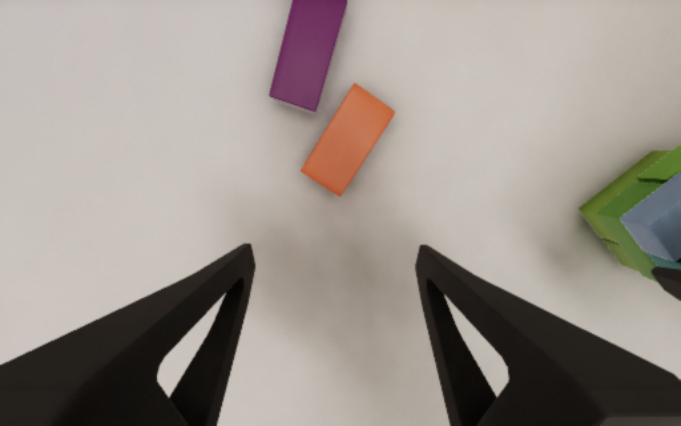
Report the depth value at pixel (116, 340). Report lengths in meters. Round it.
0.05 m
Camera distance of the purple block at (306, 47)? Report lengths in meters. Round it.
0.14 m
Determine whether the orange block at (338, 143) is located at a distance greater than 0.3 m from the camera. Return a boolean.
false
Say whether pixel (530, 226) is located less than 0.079 m from the camera that shot this. Return a boolean.
false
Where along the depth axis is pixel (385, 392), counting from the camera? Report lengths in meters. Round it.
0.21 m
Please report the distance between the lens and the green block at (653, 156). Report lengths in meters. Round it.
0.16 m
Measure the straight-line distance from pixel (573, 63) to the green block at (653, 156). Report lengths in meters. Round it.
0.08 m
